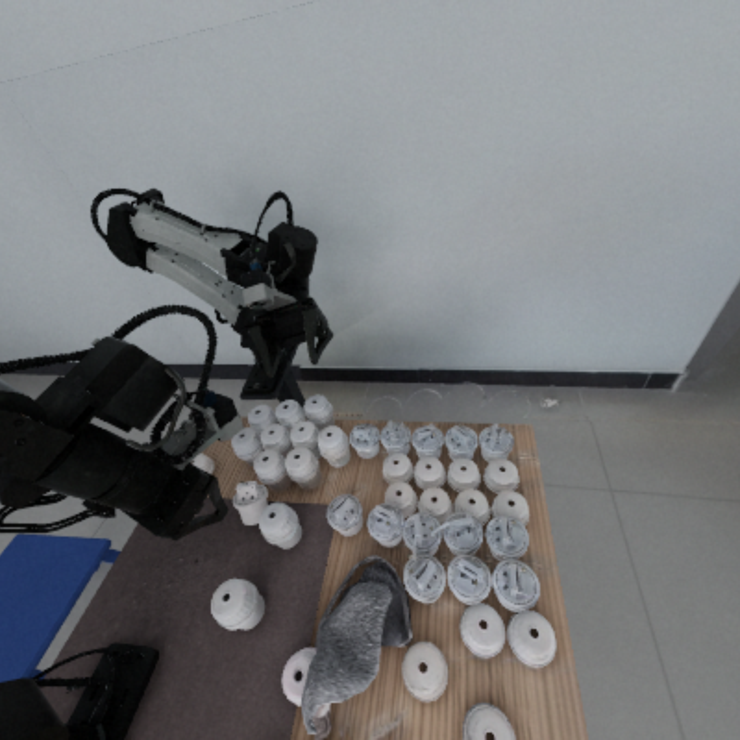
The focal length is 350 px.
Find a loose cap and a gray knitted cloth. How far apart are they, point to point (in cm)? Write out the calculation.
Loose cap: pixel (526, 646), depth ≈ 35.8 cm
Gray knitted cloth: pixel (382, 591), depth ≈ 40.8 cm
Difference in the image plane ≈ 14.9 cm
Depth difference = 40.8 - 35.8 = 5.0 cm
Straight-line distance = √(difference in the image plane² + depth difference²) = √(14.9² + 5.0²) = 15.7 cm
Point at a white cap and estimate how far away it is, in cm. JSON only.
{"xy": [295, 694], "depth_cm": 35.7}
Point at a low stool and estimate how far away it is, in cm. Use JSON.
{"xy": [19, 626], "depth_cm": 72.1}
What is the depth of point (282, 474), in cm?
53.9
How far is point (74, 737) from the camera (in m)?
0.341
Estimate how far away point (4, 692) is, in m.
0.305
